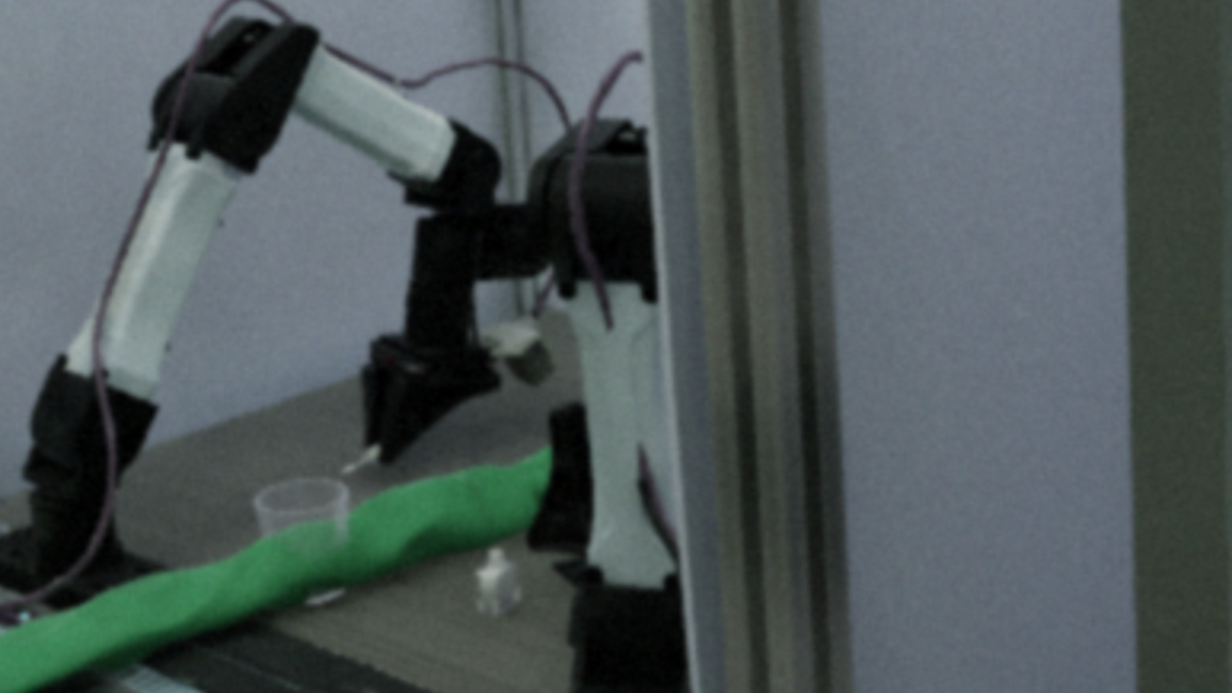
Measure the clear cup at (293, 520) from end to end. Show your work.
Real size ≈ 6.7 cm
Opposite edges: (259, 520), (347, 520)
Size in pixels = 347 - 259 = 88 px
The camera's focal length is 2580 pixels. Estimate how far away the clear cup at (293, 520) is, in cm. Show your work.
Distance = focal length · real size / size in pixels = 2580 · 6.7 / 88 = 196.4 cm
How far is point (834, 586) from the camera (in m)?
1.092
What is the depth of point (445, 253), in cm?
219.9
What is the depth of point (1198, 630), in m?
0.938
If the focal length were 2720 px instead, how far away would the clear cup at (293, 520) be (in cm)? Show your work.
Distance = focal length · real size / size in pixels = 2720 · 6.7 / 88 = 207.1 cm
